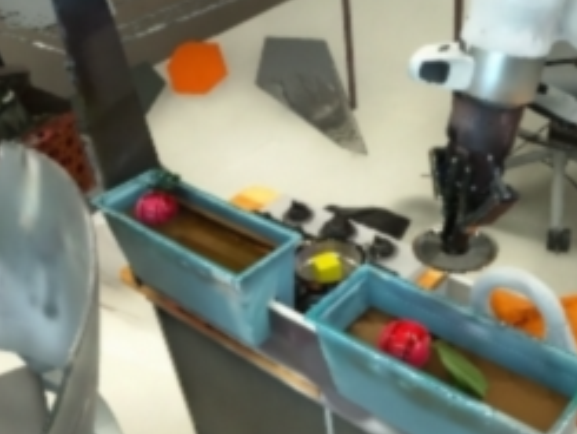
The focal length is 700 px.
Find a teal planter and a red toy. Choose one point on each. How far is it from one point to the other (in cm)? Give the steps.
Teal planter: at (545, 416), depth ~ 61.5 cm
Red toy: at (394, 336), depth ~ 65.9 cm
Offset across the image ~ 14.6 cm
Depth offset = 65.9 - 61.5 = 4.4 cm
Total distance = sqrt(offset across the image**2 + depth offset**2) = sqrt(14.6**2 + 4.4**2) = 15.2 cm
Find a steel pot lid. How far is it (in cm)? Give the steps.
Position in the image: (427, 248)
Opposite edges: (412, 245), (496, 255)
Span in pixels = sqrt((496 - 412)**2 + (255 - 245)**2) = 85 px
Actual span ~ 9.9 cm
Depth = focal length * actual span / span in pixels = 700 * 9.9 / 85 = 81.5 cm
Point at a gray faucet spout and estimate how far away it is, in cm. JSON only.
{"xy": [535, 296], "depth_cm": 61.5}
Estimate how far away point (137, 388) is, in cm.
164.0
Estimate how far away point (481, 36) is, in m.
0.663
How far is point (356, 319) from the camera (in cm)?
73.3
